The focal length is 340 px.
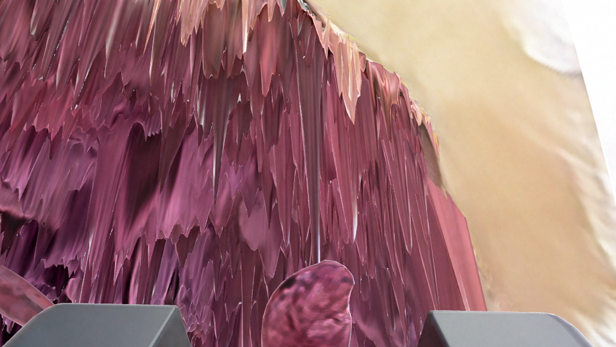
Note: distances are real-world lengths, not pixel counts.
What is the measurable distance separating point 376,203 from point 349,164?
0.058m

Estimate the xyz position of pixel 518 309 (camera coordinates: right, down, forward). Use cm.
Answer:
(13.7, 8.8, 22.2)

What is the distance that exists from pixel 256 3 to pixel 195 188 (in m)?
0.158

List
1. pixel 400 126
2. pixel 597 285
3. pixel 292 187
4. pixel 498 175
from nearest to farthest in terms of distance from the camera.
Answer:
pixel 597 285
pixel 498 175
pixel 292 187
pixel 400 126

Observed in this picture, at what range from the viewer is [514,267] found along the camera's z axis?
0.734 feet

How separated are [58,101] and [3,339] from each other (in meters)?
0.161

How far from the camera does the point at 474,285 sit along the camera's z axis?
0.233m

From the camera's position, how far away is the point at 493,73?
19.8 centimetres

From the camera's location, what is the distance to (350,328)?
0.135m

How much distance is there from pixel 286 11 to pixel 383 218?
0.572 ft

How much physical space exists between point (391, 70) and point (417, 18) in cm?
7.3

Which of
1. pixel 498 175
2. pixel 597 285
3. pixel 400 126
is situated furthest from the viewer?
pixel 400 126

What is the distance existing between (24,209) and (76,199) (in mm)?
47

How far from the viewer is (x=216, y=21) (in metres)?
0.274

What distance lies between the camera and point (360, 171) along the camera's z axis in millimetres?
244

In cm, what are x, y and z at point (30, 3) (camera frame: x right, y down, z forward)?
(-19.6, -12.0, 24.1)

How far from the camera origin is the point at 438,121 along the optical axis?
27.7 centimetres

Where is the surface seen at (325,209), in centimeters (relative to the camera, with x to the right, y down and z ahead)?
(1.3, 2.7, 25.6)

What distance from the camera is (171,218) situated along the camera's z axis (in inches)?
9.70

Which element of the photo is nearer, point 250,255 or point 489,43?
point 489,43

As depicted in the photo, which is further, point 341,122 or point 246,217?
point 246,217

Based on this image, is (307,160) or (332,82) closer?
(307,160)

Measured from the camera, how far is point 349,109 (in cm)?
22.8
